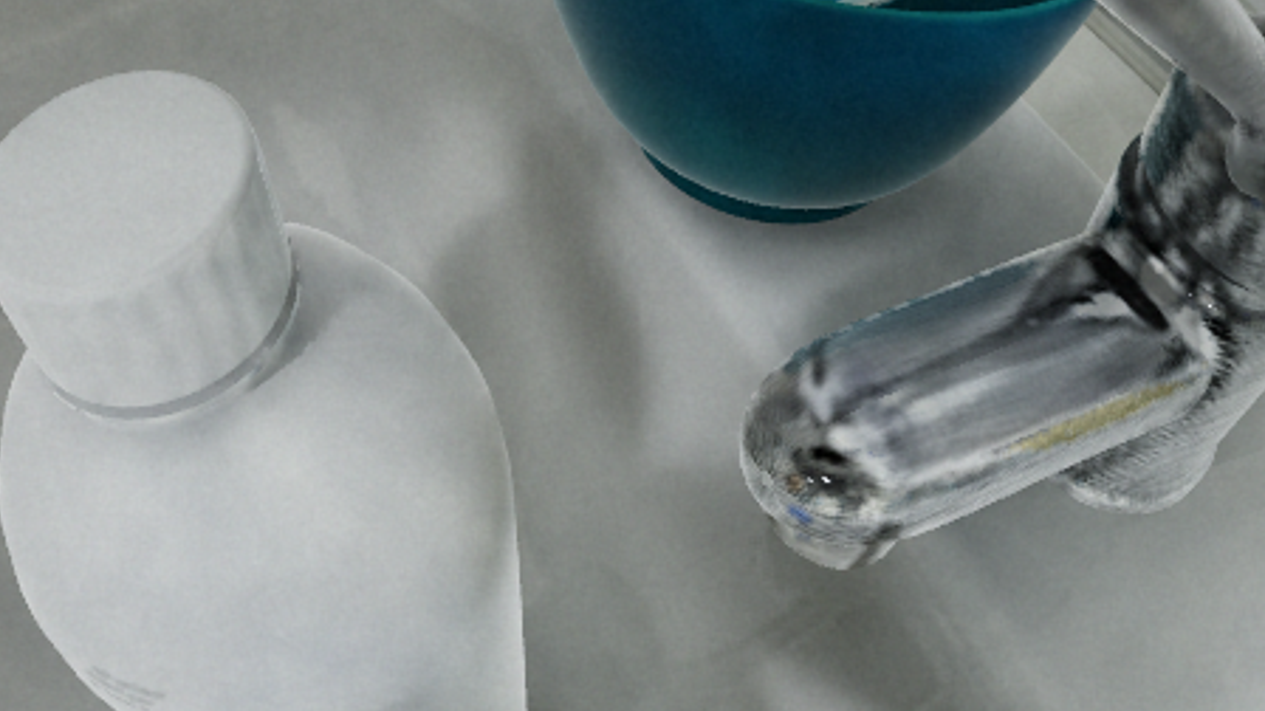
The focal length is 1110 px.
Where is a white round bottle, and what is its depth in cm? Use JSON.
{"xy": [360, 534], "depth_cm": 13.4}
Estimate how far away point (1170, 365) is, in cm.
15.8
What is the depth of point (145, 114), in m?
0.108
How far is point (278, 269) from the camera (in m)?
0.117
